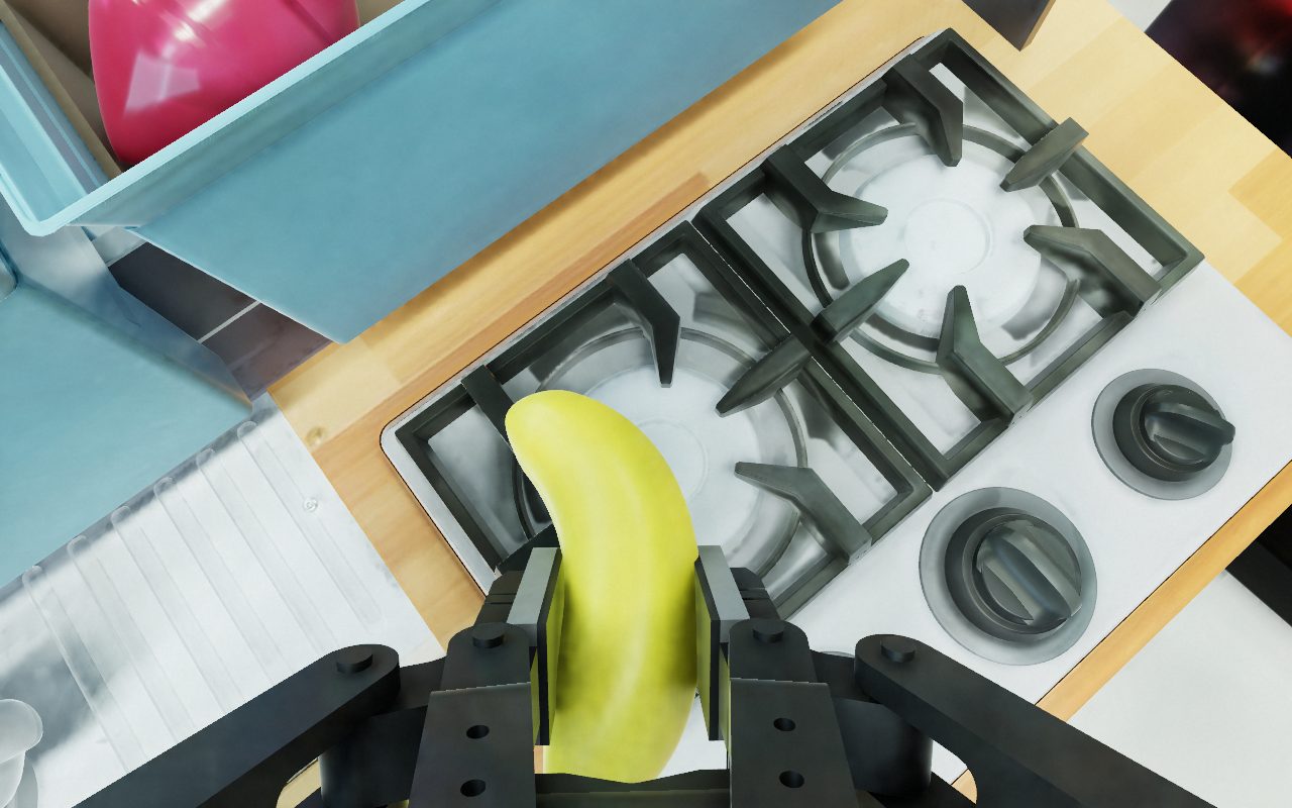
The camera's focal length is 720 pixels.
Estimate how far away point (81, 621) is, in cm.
26.4
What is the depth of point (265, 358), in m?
0.270
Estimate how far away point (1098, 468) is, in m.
0.258
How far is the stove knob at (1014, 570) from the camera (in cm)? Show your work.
Real size: about 4.3 cm
Edges: (967, 619), (1056, 529)
Size in the image = sqrt((1056 - 967)^2 + (619 - 529)^2) = 127 px
Depth = focal length * real size / size in the image = 720 * 4.3 / 127 = 24.4 cm
